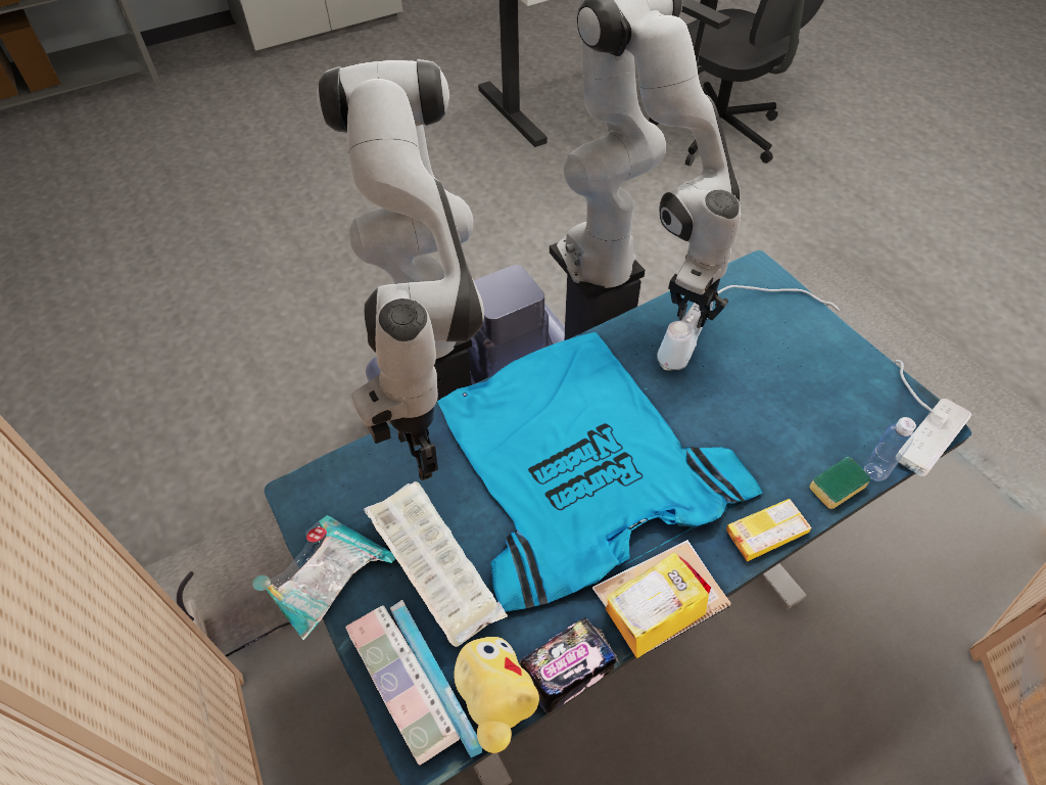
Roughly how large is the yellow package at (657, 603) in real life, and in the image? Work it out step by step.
True size: about 18.1 cm
Opposite edges: (618, 629), (700, 575)
Size in pixels = sqrt((700 - 618)^2 + (629 - 575)^2) = 98 px
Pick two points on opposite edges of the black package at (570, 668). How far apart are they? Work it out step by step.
True size: about 10.2 cm
Opposite edges: (551, 639), (585, 689)
Size in pixels = sqrt((585 - 551)^2 + (689 - 639)^2) = 60 px
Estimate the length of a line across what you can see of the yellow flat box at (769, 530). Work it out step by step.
True size: about 7.6 cm
Opposite edges: (760, 511), (777, 546)
Size in pixels = sqrt((777 - 760)^2 + (546 - 511)^2) = 39 px
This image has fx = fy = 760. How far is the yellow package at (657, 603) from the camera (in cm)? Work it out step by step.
Depth = focal length * true size / size in pixels = 760 * 18.1 / 98 = 140.4 cm
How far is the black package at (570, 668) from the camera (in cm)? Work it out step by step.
Depth = focal length * true size / size in pixels = 760 * 10.2 / 60 = 129.2 cm
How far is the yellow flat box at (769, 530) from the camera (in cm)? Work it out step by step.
Depth = focal length * true size / size in pixels = 760 * 7.6 / 39 = 148.1 cm
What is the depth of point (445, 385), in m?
1.878
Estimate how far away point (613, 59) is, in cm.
152.6
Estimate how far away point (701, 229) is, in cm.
150.7
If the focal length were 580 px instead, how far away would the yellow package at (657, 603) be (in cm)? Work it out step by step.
Depth = focal length * true size / size in pixels = 580 * 18.1 / 98 = 107.1 cm
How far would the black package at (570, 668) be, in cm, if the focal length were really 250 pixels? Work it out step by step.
Depth = focal length * true size / size in pixels = 250 * 10.2 / 60 = 42.5 cm
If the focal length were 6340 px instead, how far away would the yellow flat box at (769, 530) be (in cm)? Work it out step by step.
Depth = focal length * true size / size in pixels = 6340 * 7.6 / 39 = 1235.5 cm
